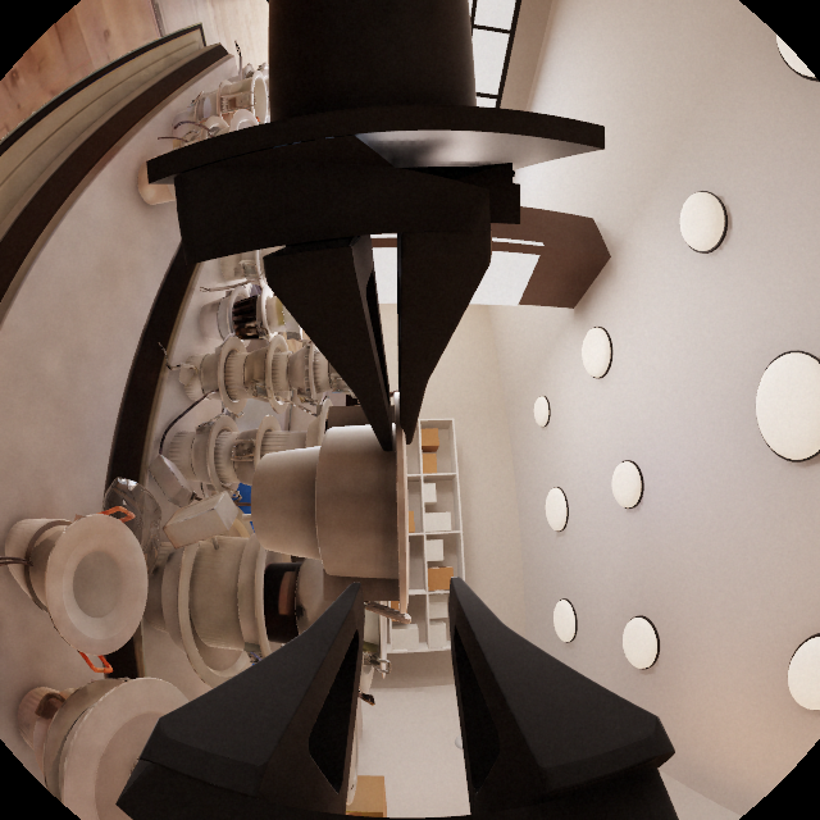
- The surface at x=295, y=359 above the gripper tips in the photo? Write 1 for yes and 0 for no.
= 1
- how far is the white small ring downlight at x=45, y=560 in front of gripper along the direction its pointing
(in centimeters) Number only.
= 1.0
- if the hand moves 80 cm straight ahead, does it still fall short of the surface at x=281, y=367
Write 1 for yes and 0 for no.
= 0
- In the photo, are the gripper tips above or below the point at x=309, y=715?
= above
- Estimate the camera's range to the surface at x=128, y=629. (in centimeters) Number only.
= 15.6
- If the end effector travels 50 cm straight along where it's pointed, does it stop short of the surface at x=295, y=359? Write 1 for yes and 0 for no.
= 0
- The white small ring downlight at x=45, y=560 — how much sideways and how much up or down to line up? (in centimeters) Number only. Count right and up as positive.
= (-21.1, -3.5)
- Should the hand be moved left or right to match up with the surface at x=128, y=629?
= left
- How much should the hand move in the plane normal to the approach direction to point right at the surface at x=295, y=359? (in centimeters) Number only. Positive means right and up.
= (-14.1, 2.8)
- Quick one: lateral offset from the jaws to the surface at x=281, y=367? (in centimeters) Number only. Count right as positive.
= -15.9
